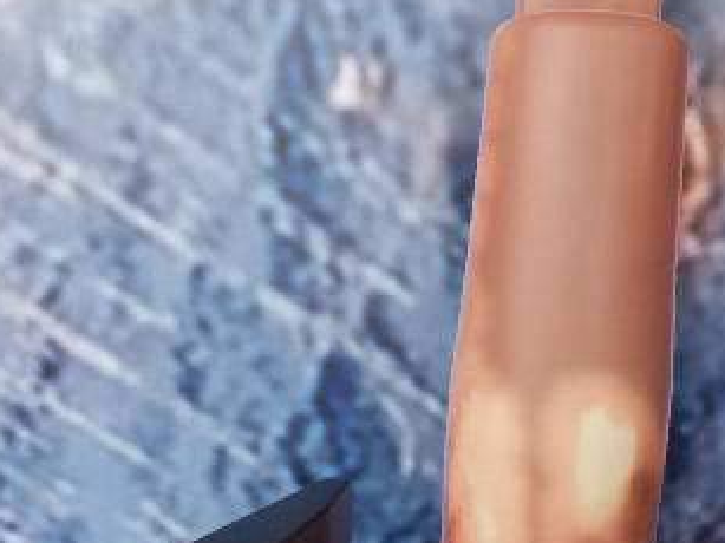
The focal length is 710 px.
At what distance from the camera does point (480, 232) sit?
0.312 feet

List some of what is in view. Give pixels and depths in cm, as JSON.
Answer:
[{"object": "chisel", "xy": [584, 421], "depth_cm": 8.7}]

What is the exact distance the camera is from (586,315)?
86 millimetres

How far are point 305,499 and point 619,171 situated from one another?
2.35 inches

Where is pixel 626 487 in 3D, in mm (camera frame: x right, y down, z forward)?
(35, 29, 88)

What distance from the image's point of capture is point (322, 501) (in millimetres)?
97

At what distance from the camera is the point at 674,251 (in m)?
0.090

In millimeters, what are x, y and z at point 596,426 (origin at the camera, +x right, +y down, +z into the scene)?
(30, 20, 87)

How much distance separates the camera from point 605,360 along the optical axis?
0.086 m

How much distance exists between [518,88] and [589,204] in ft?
0.056

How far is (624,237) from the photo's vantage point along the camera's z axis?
8.5 centimetres

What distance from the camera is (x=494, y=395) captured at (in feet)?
0.300

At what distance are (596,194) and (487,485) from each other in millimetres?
41

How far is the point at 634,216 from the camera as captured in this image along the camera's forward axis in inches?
3.35
